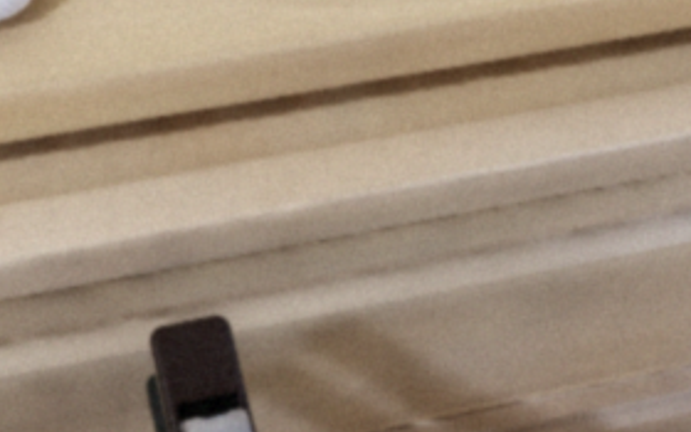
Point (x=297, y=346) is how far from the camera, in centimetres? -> 50.6cm
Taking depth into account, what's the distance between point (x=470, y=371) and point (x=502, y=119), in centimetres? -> 13.5cm
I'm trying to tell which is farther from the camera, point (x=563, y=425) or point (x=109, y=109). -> point (x=563, y=425)
